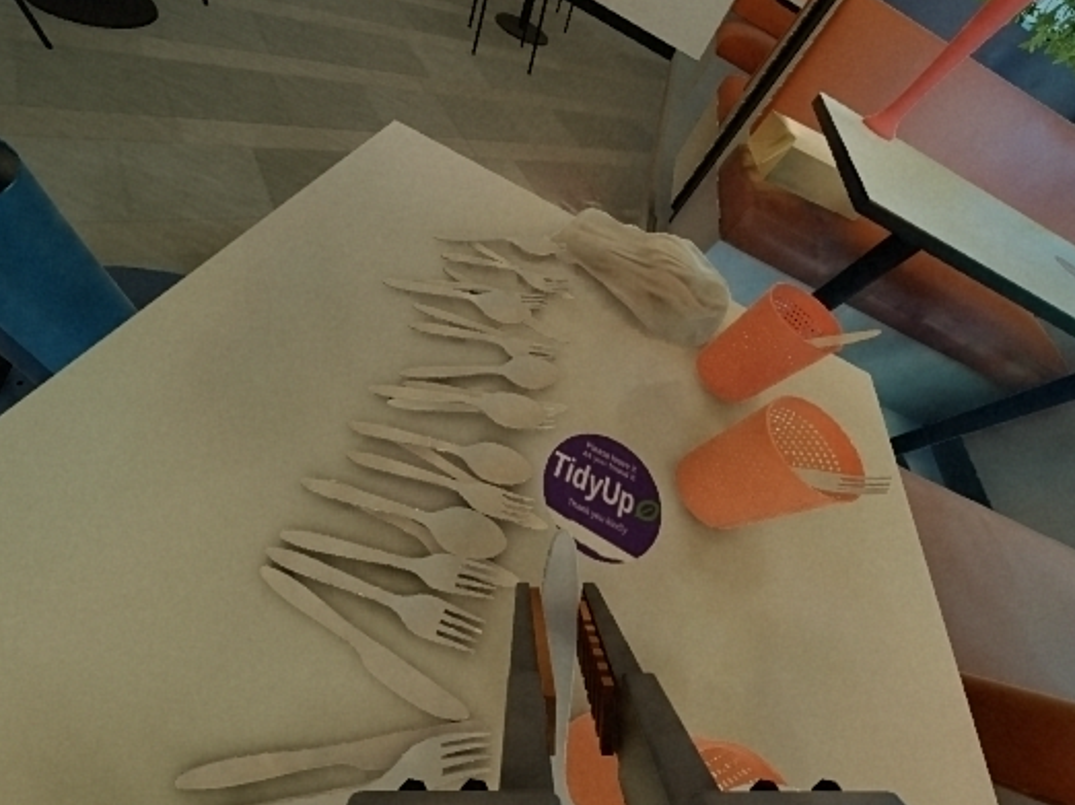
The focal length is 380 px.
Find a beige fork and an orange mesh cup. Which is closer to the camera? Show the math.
Beige fork: pixel (419, 766), depth: about 21.5 cm
Orange mesh cup: pixel (748, 330), depth: about 39.7 cm
Comparison: 21.5 < 39.7
Answer: beige fork
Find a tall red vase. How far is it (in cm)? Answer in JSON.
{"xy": [884, 124], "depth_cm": 96.0}
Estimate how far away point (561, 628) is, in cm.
10.6
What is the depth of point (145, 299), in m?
0.787
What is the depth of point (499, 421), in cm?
32.5
